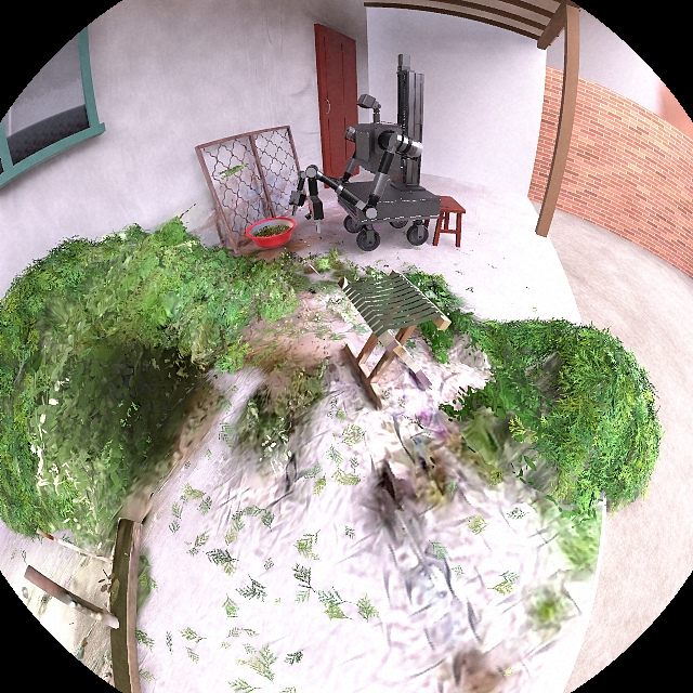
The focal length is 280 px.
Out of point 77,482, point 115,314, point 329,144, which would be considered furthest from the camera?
point 329,144

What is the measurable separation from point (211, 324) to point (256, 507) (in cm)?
81.4

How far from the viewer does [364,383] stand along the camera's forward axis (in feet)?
3.415

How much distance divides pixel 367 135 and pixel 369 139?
3.0 cm

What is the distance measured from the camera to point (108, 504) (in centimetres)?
65.5

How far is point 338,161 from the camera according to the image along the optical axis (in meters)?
2.966

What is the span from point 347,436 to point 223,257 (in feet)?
4.279

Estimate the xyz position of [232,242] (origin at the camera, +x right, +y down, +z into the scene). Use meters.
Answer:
(-0.813, -0.744, 1.821)

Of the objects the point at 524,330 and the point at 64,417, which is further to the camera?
the point at 524,330

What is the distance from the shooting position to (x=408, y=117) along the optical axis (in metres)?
1.251

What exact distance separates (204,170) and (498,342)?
6.418 feet

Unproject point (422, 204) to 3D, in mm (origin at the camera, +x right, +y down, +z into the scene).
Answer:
(454, -847, 1505)

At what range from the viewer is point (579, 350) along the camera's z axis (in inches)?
31.19

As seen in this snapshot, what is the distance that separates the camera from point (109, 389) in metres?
0.795

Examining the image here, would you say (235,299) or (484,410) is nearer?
(484,410)

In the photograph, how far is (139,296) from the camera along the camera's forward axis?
96.3 cm

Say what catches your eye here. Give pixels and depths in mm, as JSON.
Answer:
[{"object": "low red stool", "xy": [449, 207], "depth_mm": 1660}, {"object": "wooden stool", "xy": [379, 327], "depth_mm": 771}, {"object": "green leafy vegetation", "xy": [263, 278], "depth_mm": 1490}, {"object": "metal gate", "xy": [204, 168], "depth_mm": 1412}]

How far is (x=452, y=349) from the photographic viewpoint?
3.706 feet
